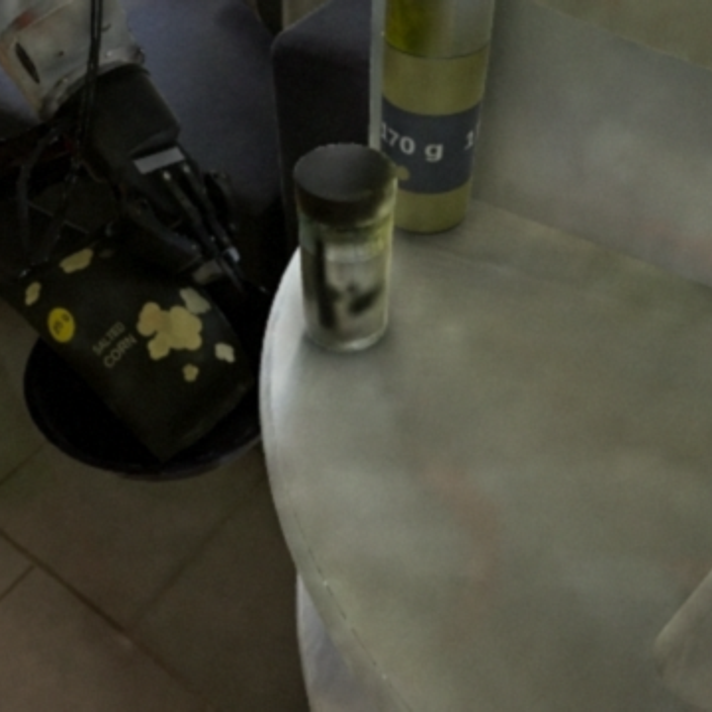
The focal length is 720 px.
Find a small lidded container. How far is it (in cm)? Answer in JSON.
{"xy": [339, 317], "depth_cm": 34.3}
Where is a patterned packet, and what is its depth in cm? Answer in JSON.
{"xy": [153, 343], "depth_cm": 49.3}
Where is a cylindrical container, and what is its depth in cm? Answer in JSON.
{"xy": [430, 121], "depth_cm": 37.0}
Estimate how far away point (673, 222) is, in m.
0.384
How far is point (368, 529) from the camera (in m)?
0.297
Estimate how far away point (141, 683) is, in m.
0.835
